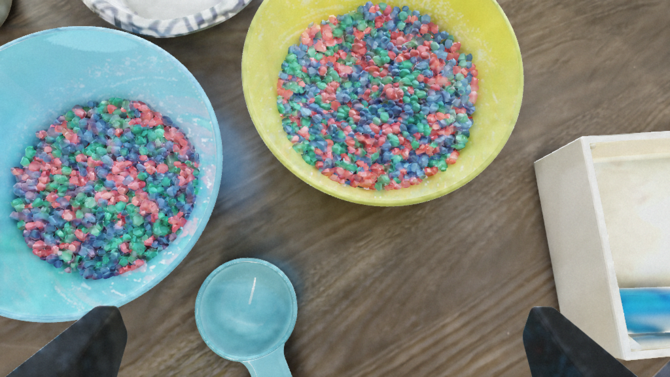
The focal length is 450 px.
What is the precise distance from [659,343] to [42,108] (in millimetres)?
422

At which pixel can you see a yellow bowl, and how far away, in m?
(485,18), 0.297 m

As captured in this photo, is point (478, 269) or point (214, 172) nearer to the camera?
point (214, 172)

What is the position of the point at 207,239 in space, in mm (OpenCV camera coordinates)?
(-91, 36, 318)

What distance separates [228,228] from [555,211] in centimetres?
23.0

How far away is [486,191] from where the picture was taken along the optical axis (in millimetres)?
333

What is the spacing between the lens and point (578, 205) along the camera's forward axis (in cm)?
28.5

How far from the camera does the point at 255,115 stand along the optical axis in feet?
0.877

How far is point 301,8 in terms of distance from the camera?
1.009ft

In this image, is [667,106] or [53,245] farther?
[667,106]

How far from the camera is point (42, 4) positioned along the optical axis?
13.84 inches

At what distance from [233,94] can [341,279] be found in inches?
6.34

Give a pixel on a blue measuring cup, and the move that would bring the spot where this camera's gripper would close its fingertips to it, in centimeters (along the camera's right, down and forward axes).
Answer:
(241, 305), offset (-6.2, 5.1, 21.0)

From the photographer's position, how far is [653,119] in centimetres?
35.0

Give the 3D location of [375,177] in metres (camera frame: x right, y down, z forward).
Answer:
(0.026, -0.007, 0.288)

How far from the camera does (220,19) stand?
12.27 inches

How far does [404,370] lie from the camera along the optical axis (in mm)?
304

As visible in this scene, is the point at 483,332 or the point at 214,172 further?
the point at 483,332

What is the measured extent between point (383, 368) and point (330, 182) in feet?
0.441
